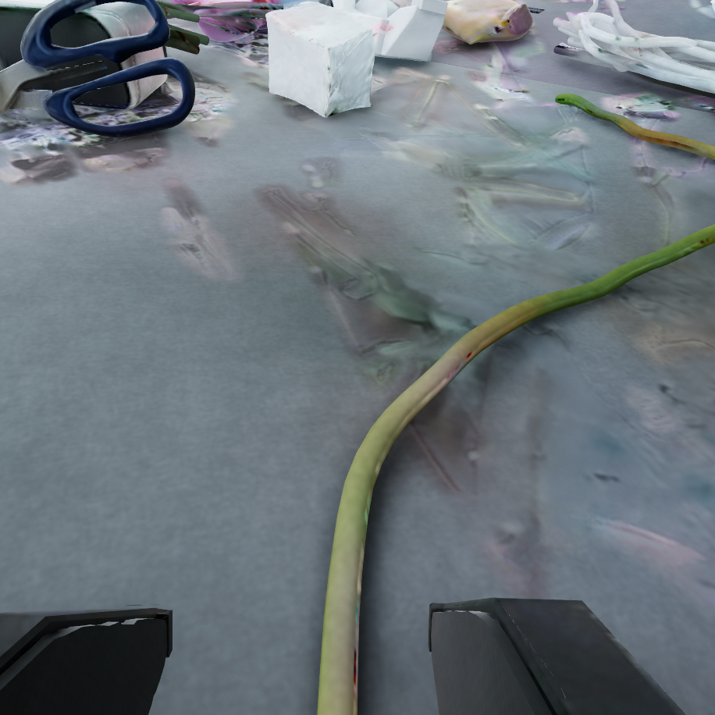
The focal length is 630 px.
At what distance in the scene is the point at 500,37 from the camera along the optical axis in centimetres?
52.3

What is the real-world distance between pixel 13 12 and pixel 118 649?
39.9 cm

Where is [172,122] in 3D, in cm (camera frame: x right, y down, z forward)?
(-10.1, -12.8, 34.5)

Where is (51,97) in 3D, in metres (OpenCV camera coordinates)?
(-0.159, -0.135, 0.329)

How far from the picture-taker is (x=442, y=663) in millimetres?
66

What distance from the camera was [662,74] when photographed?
42.4cm

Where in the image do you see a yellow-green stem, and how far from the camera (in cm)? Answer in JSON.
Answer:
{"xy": [332, 709], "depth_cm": 10.6}

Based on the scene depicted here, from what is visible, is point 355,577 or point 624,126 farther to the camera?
point 624,126

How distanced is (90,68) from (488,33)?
1.077 ft

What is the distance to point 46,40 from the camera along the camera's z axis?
0.329 meters

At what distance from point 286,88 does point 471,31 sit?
0.671 ft

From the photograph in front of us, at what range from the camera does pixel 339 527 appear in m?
0.139

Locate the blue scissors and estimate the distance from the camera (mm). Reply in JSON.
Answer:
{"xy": [42, 51], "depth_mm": 328}

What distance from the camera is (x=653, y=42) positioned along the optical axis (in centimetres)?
42.1

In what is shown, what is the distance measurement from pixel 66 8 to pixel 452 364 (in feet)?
0.985

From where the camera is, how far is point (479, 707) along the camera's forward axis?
0.157ft

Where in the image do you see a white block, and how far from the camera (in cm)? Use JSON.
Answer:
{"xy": [319, 62], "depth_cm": 36.2}

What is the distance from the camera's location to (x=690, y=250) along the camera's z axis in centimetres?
23.4

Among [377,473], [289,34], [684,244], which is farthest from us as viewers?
[289,34]

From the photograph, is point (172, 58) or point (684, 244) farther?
point (172, 58)
